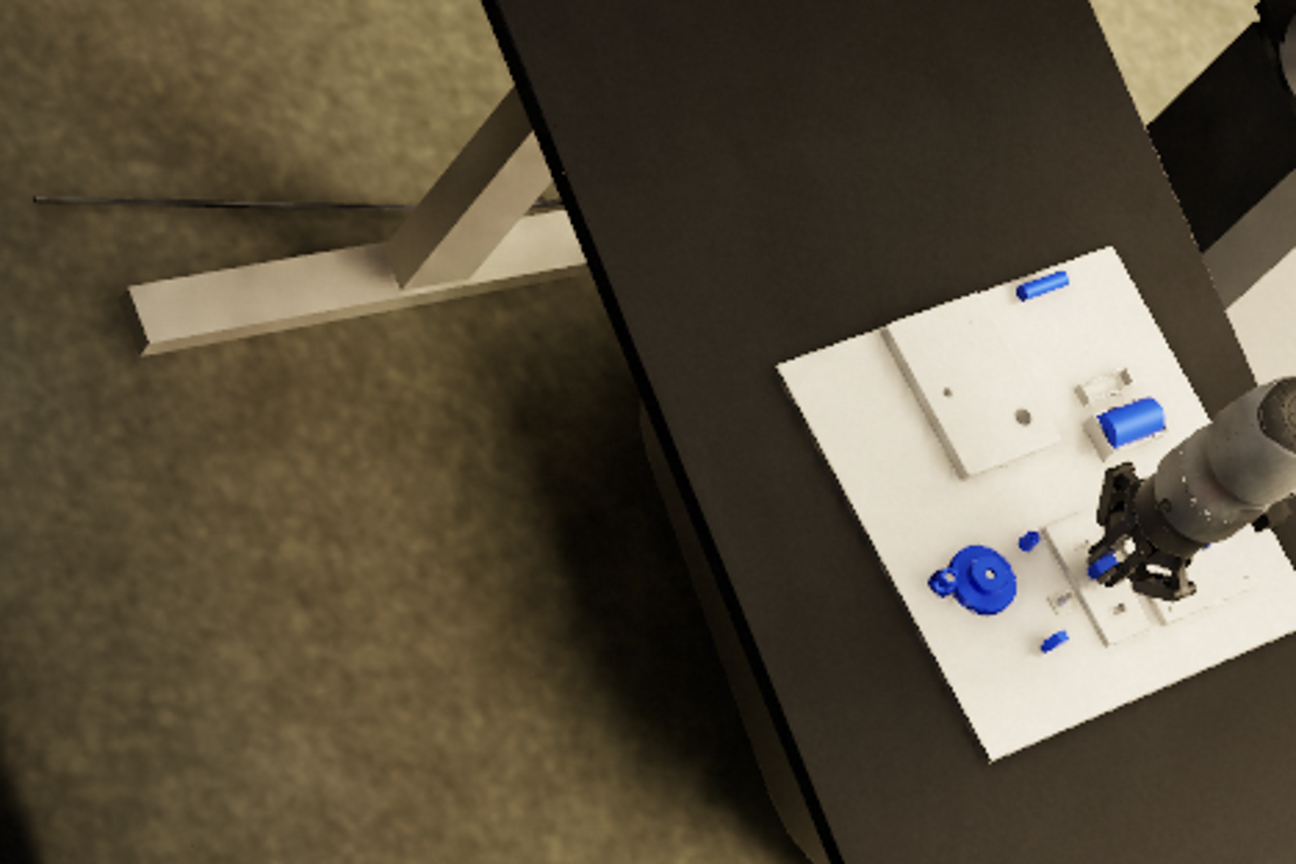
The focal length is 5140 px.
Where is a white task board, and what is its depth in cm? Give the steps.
Position in the image: (962, 386)
Endpoints: (944, 305), (1154, 691)
Size in the image = sqrt((1154 - 944)**2 + (691 - 305)**2) = 439 px
Actual size ~ 38.2 cm
Depth = focal length * actual size / size in the image = 5140 * 38.2 / 439 = 447.3 cm
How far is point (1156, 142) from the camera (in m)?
4.955
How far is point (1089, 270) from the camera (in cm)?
456.6
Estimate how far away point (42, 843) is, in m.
4.737
